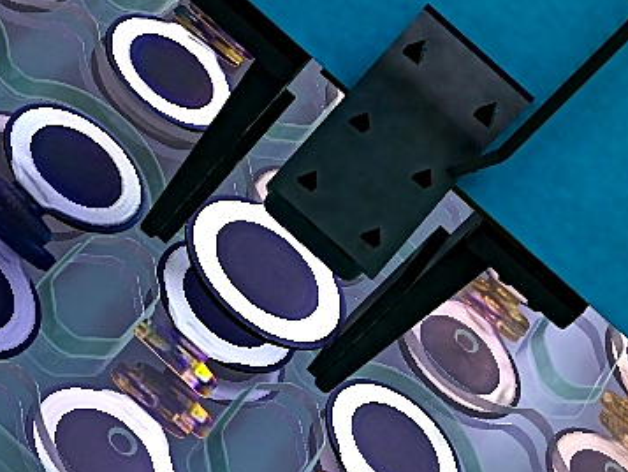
The spot at (159, 280) appears at a camera distance of sixty-six centimetres.
Of the two, the spot at (393, 6) and the spot at (62, 173), the farther is the spot at (62, 173).
From the viewpoint of this photo, the spot at (442, 43) is forty-eight centimetres away.
From where the picture was taken, the spot at (614, 99) is about forty-seven centimetres away.
Along the camera's viewing axis, the spot at (21, 258) is sixty-three centimetres out.
As far as I can tell, the spot at (102, 233) is sixty-six centimetres from the camera.
